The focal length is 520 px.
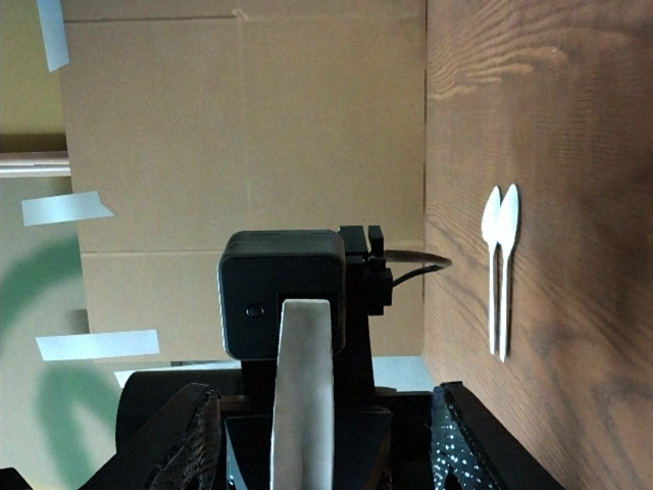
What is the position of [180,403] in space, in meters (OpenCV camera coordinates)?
(-0.024, 0.026, 0.085)

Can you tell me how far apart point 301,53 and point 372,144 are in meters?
0.188

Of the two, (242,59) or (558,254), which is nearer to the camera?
(558,254)

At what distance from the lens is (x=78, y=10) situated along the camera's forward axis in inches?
32.98

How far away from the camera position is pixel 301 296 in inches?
7.84

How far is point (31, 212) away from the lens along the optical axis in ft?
2.958

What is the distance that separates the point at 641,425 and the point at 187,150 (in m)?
0.765

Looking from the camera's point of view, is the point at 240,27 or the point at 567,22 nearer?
the point at 567,22

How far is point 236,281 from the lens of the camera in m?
0.171

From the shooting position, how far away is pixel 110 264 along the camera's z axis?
36.22 inches

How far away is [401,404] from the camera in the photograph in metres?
0.202

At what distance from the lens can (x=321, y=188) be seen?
2.925 ft

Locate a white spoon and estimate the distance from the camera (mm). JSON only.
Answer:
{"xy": [507, 209], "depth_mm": 464}

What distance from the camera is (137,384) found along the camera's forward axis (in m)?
0.274

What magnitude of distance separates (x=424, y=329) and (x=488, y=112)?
482mm

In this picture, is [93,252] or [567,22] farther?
[93,252]

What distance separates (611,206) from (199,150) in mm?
699

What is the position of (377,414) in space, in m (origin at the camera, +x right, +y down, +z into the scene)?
(0.017, 0.057, 0.175)
